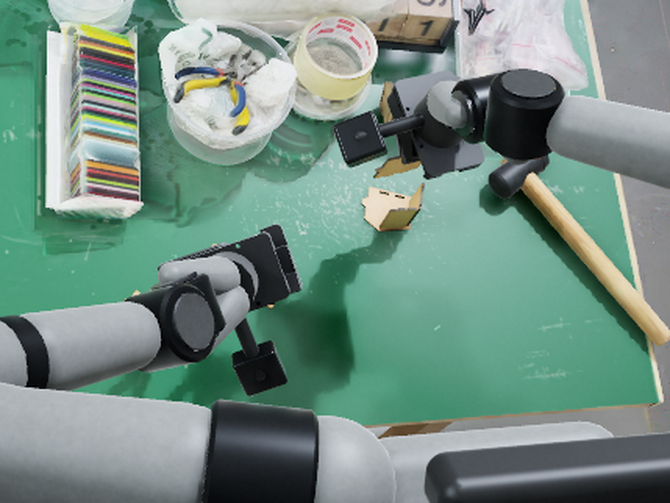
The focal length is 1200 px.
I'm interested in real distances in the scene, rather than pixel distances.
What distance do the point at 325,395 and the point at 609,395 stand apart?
1.094 ft

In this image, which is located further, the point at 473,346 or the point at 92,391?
the point at 473,346

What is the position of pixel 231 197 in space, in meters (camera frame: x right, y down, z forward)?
(-0.116, -0.061, 1.356)

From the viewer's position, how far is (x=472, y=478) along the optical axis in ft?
2.114

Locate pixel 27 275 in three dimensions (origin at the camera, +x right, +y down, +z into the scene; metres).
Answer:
(-0.325, 0.026, 1.277)

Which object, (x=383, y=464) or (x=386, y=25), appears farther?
(x=386, y=25)

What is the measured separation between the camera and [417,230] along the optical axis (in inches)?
54.72

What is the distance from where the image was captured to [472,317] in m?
1.366

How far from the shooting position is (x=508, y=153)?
3.355 feet

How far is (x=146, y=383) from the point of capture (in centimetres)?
126.3

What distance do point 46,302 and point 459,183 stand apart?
0.495 metres

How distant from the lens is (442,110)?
1080mm

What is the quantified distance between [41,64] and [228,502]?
83.0 centimetres

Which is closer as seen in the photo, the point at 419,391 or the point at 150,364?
the point at 150,364

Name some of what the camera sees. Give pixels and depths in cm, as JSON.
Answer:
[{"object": "tan wooden structure", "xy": [372, 205], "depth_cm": 138.5}, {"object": "mallet", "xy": [595, 258], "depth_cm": 139.4}]

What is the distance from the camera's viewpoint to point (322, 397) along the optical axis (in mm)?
1297

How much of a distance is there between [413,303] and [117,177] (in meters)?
0.355

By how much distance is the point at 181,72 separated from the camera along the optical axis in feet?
4.230
